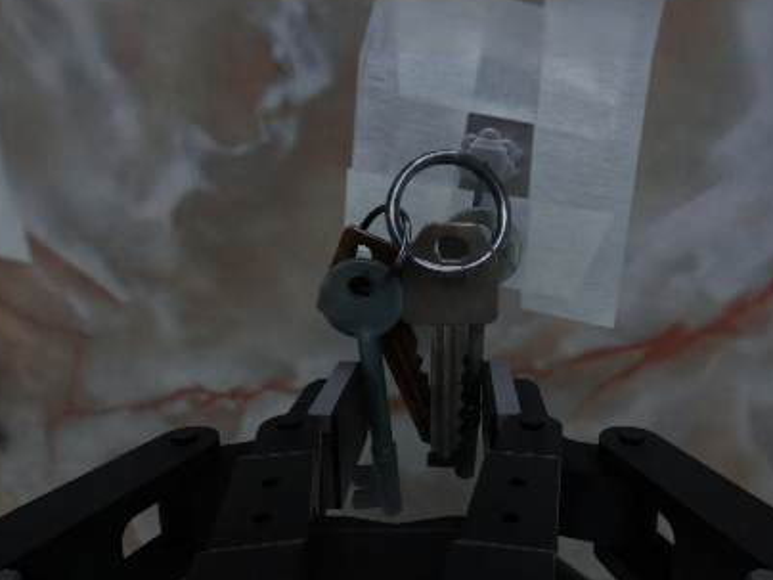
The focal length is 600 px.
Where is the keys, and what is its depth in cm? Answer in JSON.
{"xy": [395, 295], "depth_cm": 14.8}
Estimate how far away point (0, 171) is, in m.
0.21
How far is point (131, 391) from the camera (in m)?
0.25
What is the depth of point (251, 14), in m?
0.18
